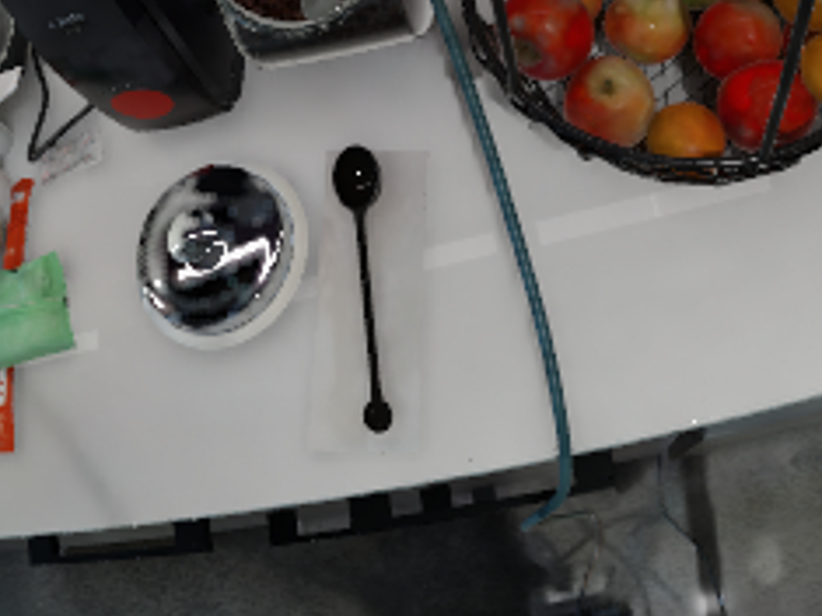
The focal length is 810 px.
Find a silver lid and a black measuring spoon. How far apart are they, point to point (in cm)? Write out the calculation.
Silver lid: at (225, 257), depth ≈ 58.5 cm
Black measuring spoon: at (348, 187), depth ≈ 60.6 cm
Difference across the image ≈ 10.3 cm
Depth difference = 60.6 - 58.5 = 2.1 cm
Straight-line distance = √(difference across the image² + depth difference²) = √(10.3² + 2.1²) = 10.5 cm
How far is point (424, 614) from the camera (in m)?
1.332
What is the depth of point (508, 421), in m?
0.539
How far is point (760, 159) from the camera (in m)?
0.434
